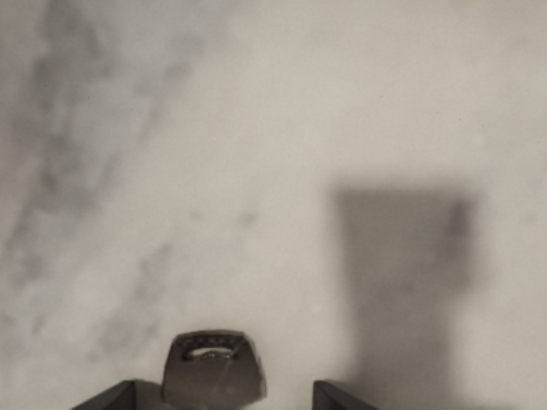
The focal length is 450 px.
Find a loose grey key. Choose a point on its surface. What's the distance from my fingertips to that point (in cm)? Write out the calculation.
Where the fingertips would meet: pixel (224, 405), depth ≈ 10.9 cm
Loose grey key: pixel (187, 383), depth ≈ 10.6 cm
Forward = object depth − fingertip depth = 10.6 − 10.9 = -0.3 cm
Right of the fingertips ≈ -0.9 cm
Down from the fingertips ≈ -0.6 cm
Total distance = √(forward² + right² + down²) = √((-0.3)² + (-0.9)² + (-0.6)²) = 1.1 cm
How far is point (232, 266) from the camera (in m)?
0.105
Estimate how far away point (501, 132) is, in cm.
10.0
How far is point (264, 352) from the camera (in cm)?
10.8
